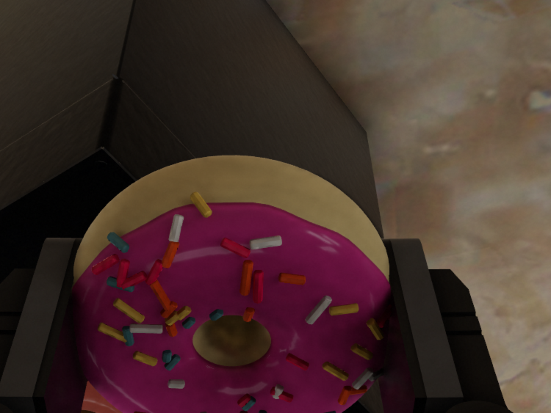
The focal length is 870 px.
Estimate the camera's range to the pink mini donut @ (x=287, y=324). about 13.5 centimetres
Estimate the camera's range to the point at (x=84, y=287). about 13.3 centimetres
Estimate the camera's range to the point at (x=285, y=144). about 28.9 centimetres
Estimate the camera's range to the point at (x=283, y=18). about 35.5 centimetres
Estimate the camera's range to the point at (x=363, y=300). about 13.4 centimetres
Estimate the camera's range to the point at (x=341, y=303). about 13.3 centimetres
